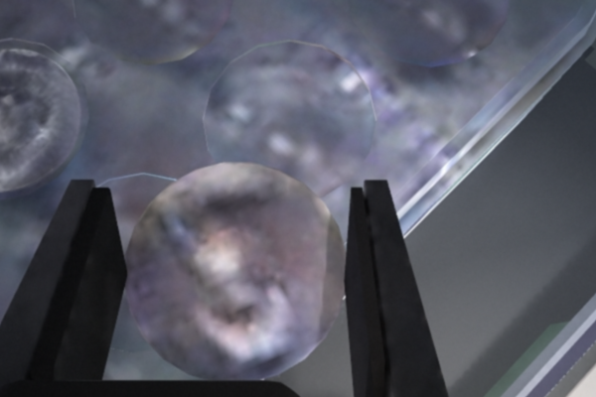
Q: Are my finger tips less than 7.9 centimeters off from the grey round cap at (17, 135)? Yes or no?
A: No.
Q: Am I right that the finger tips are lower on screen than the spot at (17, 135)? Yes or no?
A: Yes.
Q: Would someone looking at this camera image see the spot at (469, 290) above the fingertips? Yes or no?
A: No.
